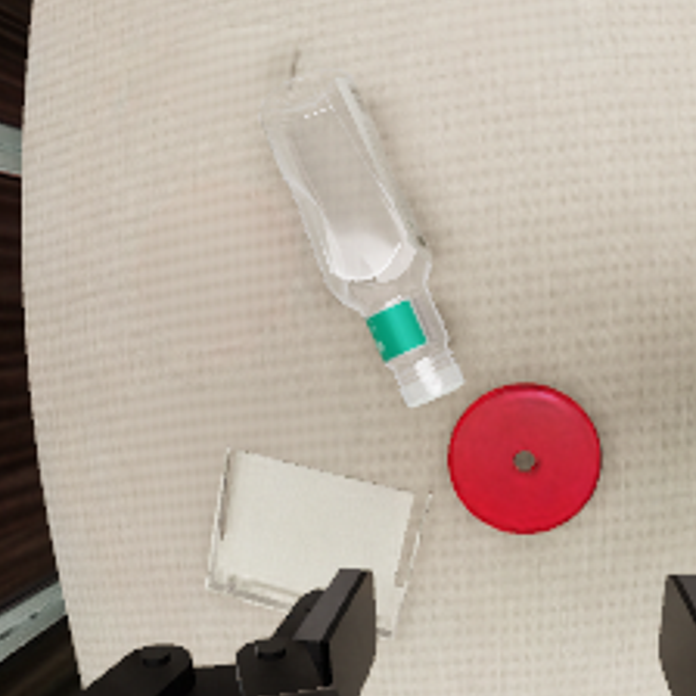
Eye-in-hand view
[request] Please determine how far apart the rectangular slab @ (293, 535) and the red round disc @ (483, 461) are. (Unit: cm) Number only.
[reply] 14.1
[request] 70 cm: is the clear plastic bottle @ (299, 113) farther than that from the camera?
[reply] No.
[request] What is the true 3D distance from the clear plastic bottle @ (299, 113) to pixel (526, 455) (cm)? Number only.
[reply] 24.9
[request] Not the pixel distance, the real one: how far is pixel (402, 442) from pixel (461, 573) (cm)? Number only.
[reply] 9.6
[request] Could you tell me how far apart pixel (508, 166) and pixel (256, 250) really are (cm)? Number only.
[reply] 17.2
